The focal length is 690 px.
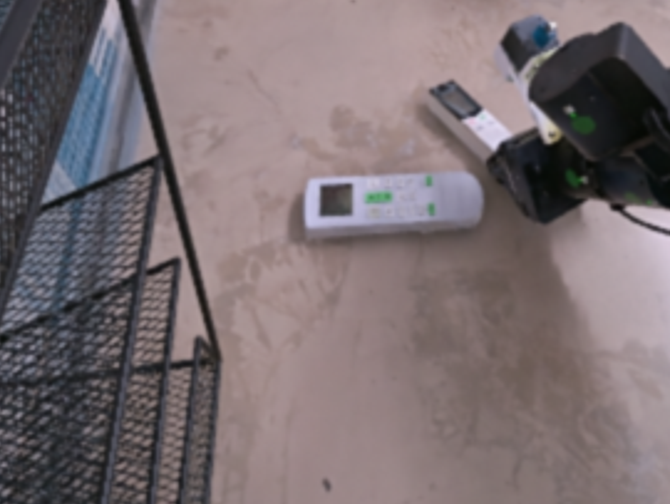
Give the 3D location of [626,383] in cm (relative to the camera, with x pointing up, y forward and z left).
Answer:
(-9.3, 47.2, -20.5)

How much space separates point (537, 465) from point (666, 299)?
169 millimetres

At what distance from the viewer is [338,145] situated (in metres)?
0.635

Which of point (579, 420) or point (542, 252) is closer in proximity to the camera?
point (579, 420)

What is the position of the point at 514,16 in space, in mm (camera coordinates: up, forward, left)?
(270, 739, -203)

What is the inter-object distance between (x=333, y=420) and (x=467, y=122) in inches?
11.14

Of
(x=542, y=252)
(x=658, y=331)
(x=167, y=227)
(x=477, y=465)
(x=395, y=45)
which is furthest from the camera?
(x=395, y=45)

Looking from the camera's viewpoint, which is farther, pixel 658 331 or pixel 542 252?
pixel 542 252

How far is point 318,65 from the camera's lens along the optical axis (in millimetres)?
706

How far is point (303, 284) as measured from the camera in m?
0.548

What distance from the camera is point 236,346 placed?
0.523 meters

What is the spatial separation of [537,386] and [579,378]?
0.031 metres

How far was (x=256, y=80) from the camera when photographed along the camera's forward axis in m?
0.697

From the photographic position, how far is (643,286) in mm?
516

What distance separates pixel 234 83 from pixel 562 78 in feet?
1.291

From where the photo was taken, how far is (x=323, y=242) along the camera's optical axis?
57.0 cm

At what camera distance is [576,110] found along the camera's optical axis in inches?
14.98
